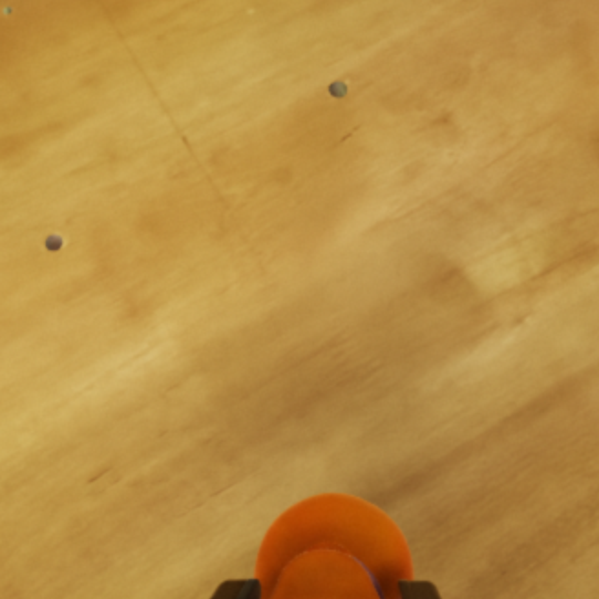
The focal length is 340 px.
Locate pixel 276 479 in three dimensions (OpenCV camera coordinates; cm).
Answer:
(-0.8, 7.9, 14.2)

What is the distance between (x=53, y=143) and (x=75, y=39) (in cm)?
6.0

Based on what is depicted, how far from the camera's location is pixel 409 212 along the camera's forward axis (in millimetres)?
168

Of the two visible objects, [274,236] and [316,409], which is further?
[274,236]

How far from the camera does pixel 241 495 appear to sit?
5.61 inches

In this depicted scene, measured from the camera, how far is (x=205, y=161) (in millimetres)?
191

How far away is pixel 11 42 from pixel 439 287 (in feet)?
0.835

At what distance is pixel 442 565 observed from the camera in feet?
0.397

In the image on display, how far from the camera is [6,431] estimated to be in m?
0.167

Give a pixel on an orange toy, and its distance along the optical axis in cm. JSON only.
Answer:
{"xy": [336, 574], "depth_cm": 4.3}

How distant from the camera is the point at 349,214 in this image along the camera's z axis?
0.565 ft

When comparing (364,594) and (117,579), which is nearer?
(364,594)

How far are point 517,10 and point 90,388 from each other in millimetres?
287

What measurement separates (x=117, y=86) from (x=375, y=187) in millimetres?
142

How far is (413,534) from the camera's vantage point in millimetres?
126

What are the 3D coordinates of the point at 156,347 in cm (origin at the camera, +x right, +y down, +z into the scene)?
(-6.2, 2.5, 16.8)

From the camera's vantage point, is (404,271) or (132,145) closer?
(404,271)

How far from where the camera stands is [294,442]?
145 millimetres
